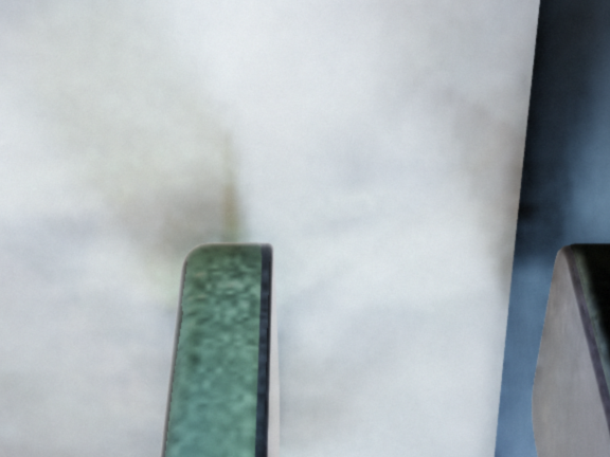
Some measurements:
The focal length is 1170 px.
What's the z-distance of the spot at pixel (316,334) from the camera? Use cm.
10.5 centimeters

I'd like to know which is nearer the camera: the spot at pixel (319,271) or the spot at pixel (605,381).
The spot at pixel (605,381)

the depth at the spot at pixel (11,389)? Use cm.
10.7 centimeters

How far off is the spot at pixel (185,150) from whoever took this picture? Use cm.
9.1 centimeters

Distance from camera to the spot at pixel (81,223): does it exceed 20 centimeters?
No

Tell me the distance from the viewpoint to the spot at pixel (445,196). Use cm.
9.4 centimeters

